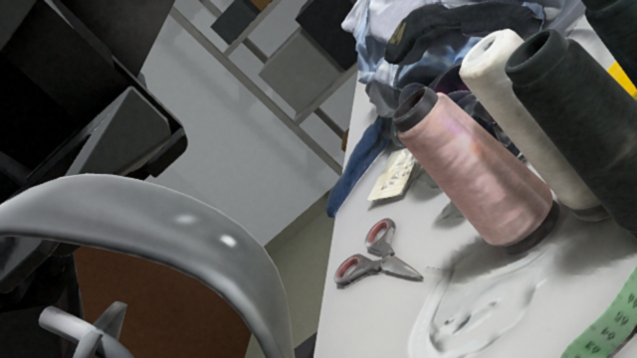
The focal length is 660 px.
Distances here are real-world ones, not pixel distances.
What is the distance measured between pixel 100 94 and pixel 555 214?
0.317 m

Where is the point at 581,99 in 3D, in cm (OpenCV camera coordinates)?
(12.6, -3.8, 31.8)

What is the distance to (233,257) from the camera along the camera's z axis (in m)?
0.096

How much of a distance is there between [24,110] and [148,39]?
0.157 ft

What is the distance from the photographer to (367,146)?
823 millimetres

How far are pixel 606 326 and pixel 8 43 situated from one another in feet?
0.900

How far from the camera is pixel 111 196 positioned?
3.97 inches

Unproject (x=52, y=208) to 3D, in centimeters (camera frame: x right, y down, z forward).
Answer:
(-3.9, 0.4, 9.6)

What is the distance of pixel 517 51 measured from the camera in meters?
0.343

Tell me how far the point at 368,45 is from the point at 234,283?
0.668 metres

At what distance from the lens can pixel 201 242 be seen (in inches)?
3.72

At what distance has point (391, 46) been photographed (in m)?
0.660

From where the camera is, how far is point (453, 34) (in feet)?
2.166

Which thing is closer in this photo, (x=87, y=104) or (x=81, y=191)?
(x=81, y=191)

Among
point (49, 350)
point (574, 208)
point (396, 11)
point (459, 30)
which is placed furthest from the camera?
point (396, 11)

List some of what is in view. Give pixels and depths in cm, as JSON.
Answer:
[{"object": "pink thread cone", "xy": [524, 197], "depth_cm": 41.5}, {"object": "dark blue-grey garment", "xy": [374, 134], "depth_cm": 83.1}, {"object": "black thread cone", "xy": [579, 126], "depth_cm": 32.4}]

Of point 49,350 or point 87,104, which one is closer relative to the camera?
point 87,104

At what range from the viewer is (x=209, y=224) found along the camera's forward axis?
3.97 inches
